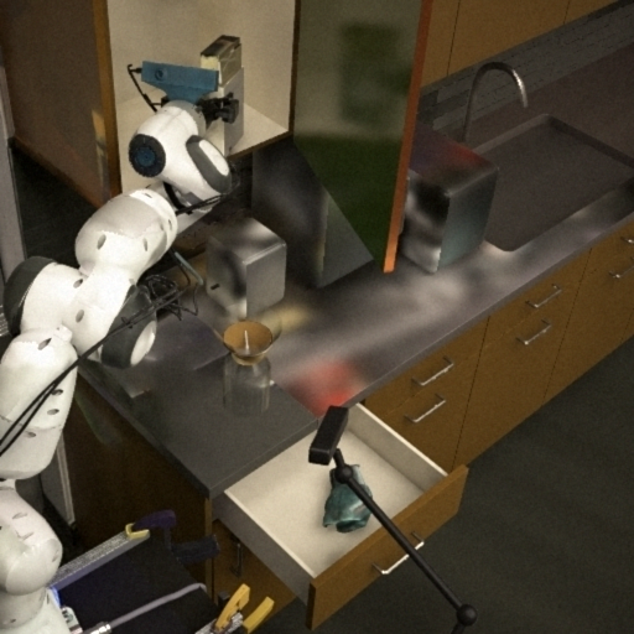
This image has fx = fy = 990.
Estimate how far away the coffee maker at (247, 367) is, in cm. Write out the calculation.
Physical span ≈ 25.6 cm
Edges: (247, 302), (247, 418)
Span in pixels = 418 − 302 = 116 px
Distance = focal length × physical span / span in pixels = 990 × 25.6 / 116 = 218.5 cm
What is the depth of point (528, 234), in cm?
278.3
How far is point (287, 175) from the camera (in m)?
2.341
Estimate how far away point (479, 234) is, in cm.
260.5
